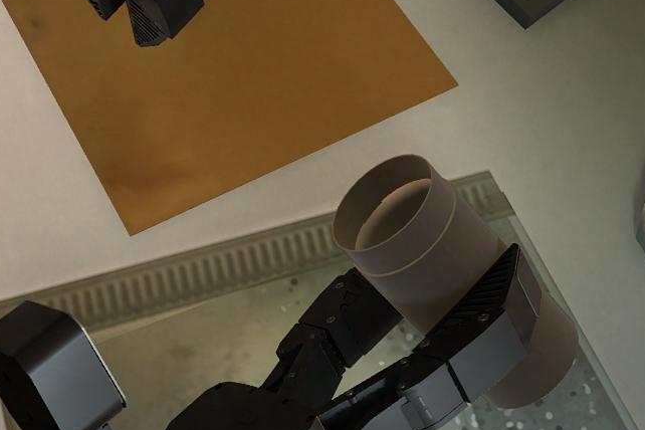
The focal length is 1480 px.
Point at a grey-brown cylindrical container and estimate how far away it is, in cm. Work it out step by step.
Location: (391, 206)
Endpoints: (369, 281), (458, 192)
Size in the image = √((458 − 369)² + (281 − 192)²) = 126 px
Physical size ≈ 5.7 cm
Depth = focal length × physical size / size in the image = 1480 × 5.7 / 126 = 67.0 cm
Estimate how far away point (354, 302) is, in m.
0.698
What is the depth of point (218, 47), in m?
0.839
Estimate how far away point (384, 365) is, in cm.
77.4
